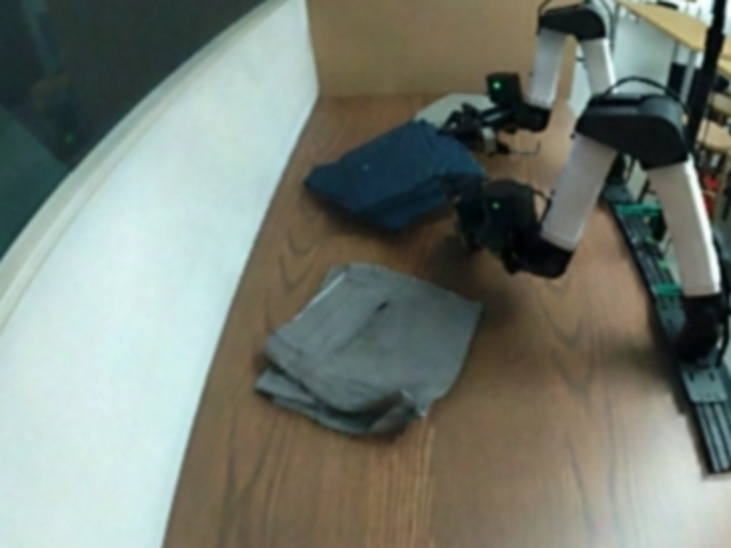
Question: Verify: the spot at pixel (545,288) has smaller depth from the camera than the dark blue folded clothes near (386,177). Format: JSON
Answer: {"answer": true}

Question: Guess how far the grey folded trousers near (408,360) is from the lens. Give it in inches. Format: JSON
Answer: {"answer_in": 26.4}

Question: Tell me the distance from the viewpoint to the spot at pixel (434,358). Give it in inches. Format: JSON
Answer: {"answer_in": 26.3}

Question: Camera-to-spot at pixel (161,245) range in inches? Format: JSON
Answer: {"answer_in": 23.8}

